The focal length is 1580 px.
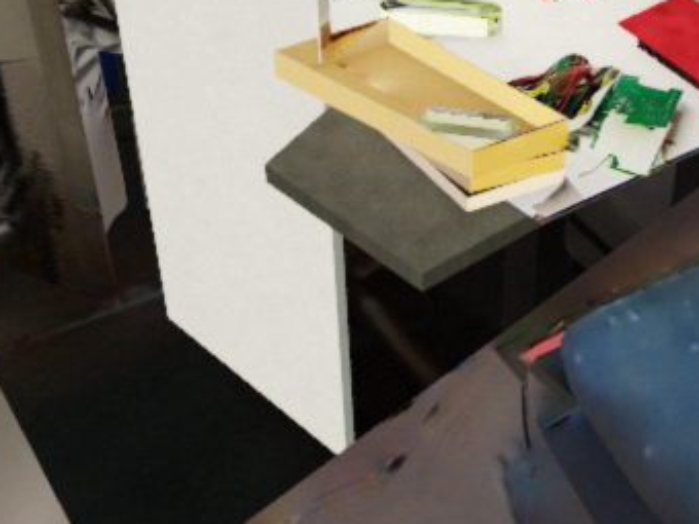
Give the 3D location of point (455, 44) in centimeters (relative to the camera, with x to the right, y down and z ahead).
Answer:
(14.9, -30.6, 222.7)

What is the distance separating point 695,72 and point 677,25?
11.0cm

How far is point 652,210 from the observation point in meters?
2.66

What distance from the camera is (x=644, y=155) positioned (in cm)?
203.5

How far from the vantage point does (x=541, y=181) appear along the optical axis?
198.5 cm

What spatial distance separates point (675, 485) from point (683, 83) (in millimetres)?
680

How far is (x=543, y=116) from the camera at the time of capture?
195.9cm

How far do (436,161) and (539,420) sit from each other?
362 millimetres

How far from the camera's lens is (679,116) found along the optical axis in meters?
2.09

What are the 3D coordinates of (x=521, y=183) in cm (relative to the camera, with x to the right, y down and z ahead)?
(21.4, -9.7, 197.3)

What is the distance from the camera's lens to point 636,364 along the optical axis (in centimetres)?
181.2

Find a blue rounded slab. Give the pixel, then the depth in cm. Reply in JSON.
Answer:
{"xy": [679, 377], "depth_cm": 179.4}

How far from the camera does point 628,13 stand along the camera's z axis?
2266mm

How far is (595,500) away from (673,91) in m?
0.62

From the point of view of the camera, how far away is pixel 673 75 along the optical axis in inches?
84.91
